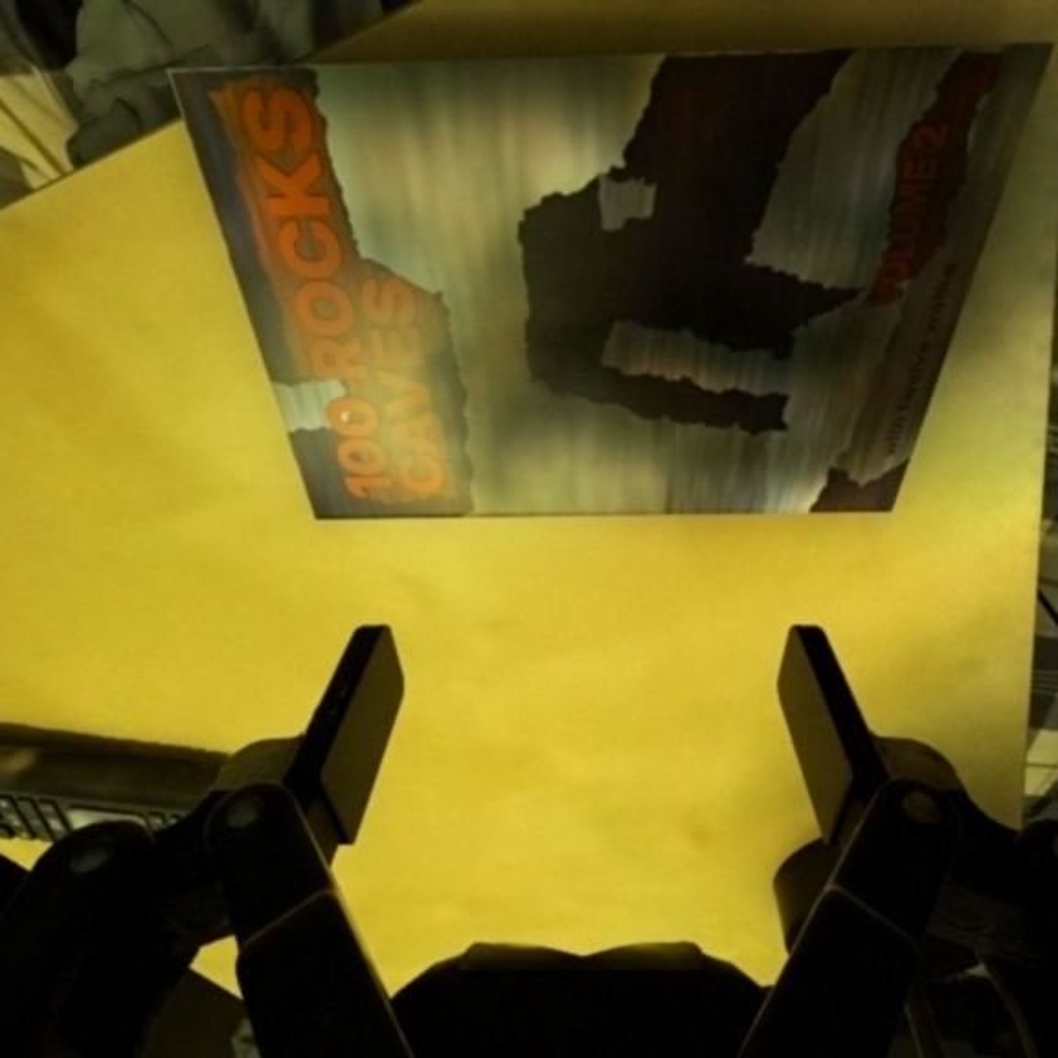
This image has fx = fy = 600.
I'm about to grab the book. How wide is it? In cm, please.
Approx. 10 centimeters.
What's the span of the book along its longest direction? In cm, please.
Approx. 17 centimeters.
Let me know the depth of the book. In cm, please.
Approx. 15 centimeters.
